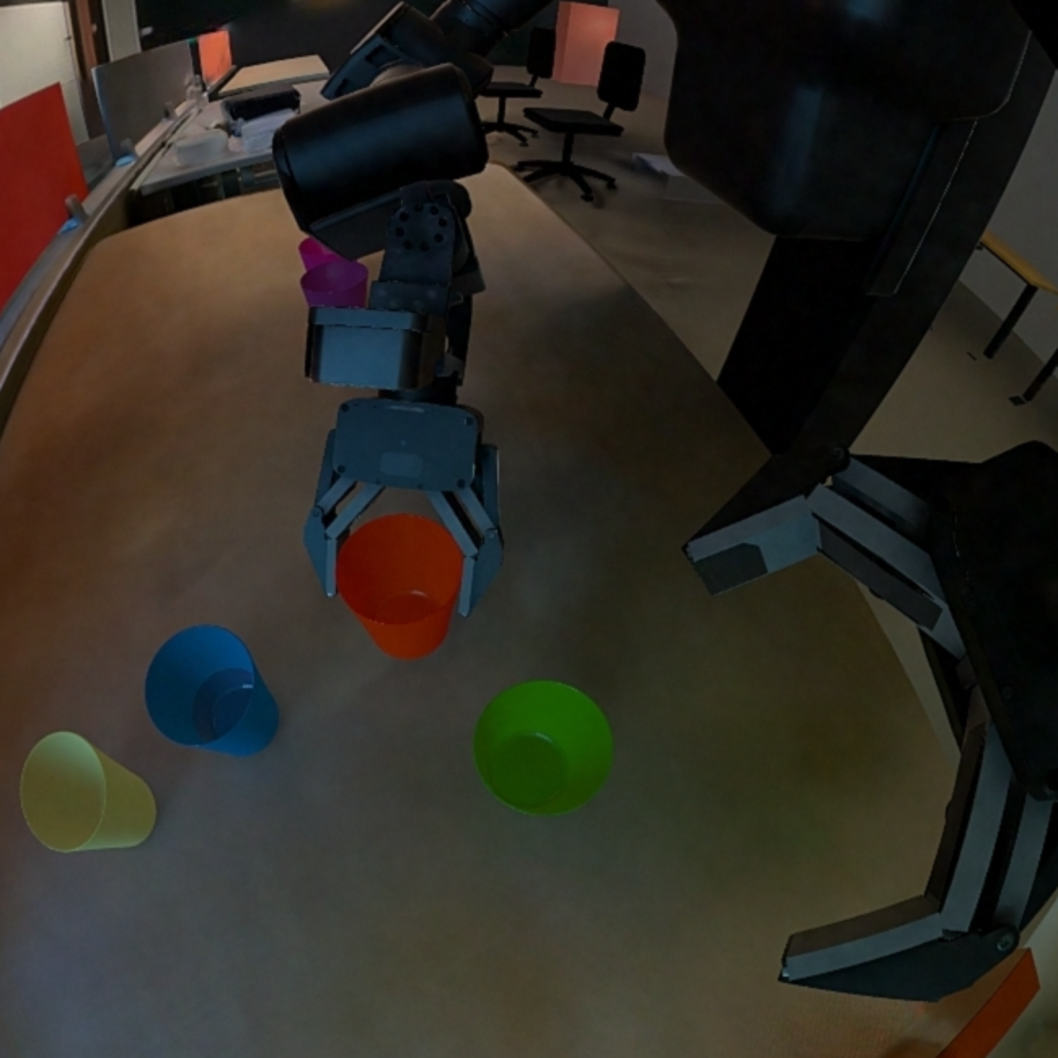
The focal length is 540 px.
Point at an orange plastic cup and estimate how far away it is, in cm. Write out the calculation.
Position in the image: (418, 602)
Edge pixels: (377, 645), (415, 515)
Size in pixels = √((415 − 377)² + (645 − 515)²) = 135 px
Actual size ≈ 9.0 cm
Depth = focal length × actual size ÷ size in pixels = 540 × 9.0 ÷ 135 = 36.0 cm
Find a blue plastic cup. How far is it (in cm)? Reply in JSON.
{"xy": [198, 672], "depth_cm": 32.3}
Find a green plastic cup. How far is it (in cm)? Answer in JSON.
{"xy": [537, 773], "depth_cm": 34.9}
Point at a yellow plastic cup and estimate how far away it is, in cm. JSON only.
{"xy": [82, 778], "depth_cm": 27.4}
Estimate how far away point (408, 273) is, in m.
0.238
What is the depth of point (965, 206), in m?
0.314
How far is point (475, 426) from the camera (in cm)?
28.0
